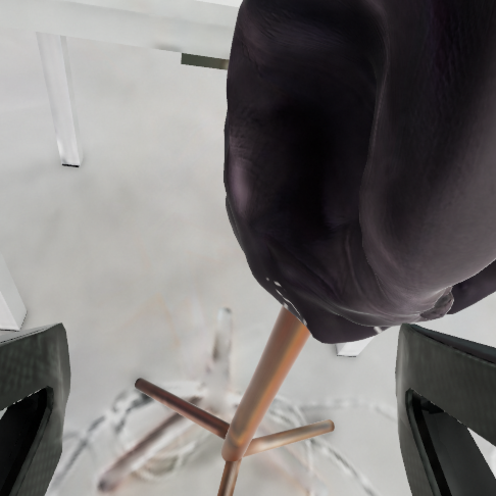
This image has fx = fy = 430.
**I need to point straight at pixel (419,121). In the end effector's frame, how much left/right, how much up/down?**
right by 42 millimetres / up by 42 millimetres

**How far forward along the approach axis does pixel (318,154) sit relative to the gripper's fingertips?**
88 millimetres

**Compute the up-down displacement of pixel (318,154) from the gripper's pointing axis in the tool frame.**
up by 28 millimetres

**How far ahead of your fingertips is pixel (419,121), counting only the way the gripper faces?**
25 millimetres

